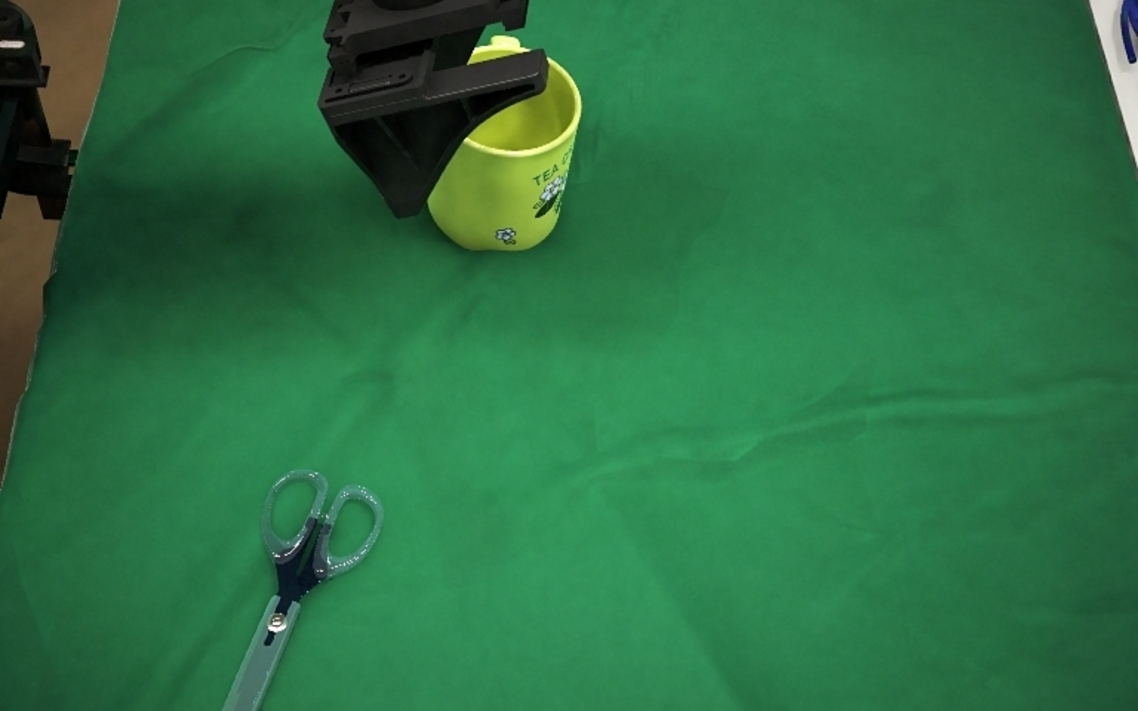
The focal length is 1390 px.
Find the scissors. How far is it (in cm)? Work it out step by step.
Location: (300, 587)
Edge pixels: (263, 509), (328, 578)
Span in the image = √((328 − 263)² + (578 − 509)²) = 95 px
Physical span ≈ 5.2 cm
Distance = focal length × physical span / span in the image = 1390 × 5.2 / 95 = 76.1 cm
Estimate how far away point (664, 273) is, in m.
0.86
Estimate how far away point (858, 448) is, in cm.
80.8
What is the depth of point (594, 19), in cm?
97.0
